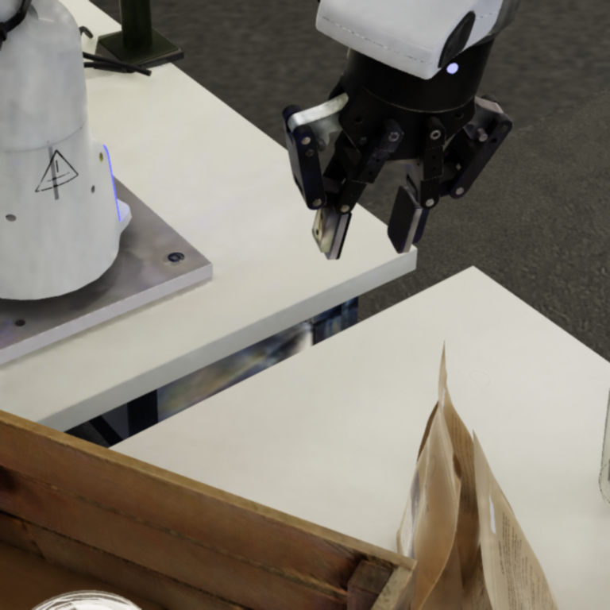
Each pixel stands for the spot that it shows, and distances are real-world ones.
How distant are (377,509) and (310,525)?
0.678ft

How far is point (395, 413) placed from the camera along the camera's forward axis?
117.5 centimetres

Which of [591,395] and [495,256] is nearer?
[591,395]

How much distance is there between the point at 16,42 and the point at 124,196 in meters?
0.30

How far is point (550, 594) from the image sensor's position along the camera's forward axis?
3.015 ft

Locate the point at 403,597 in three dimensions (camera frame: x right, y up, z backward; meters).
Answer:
(0.059, -0.174, -0.864)

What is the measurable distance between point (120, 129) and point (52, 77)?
1.194 ft

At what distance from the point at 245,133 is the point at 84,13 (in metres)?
0.32

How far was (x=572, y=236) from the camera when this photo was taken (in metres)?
2.60

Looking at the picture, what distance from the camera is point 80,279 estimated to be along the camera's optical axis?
121.7cm

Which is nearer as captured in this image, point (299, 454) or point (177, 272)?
point (299, 454)

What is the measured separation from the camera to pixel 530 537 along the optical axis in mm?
1072

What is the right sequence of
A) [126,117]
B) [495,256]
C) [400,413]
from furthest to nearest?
[495,256]
[126,117]
[400,413]

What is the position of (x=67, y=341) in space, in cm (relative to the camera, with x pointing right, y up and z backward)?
(-19.9, -3.0, -121.5)

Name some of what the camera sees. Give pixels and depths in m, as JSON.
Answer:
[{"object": "brown paper bag", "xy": [512, 561], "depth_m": 0.876}]

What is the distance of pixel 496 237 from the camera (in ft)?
8.52

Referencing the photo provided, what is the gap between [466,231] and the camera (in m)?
2.61

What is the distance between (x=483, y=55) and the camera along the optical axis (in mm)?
761
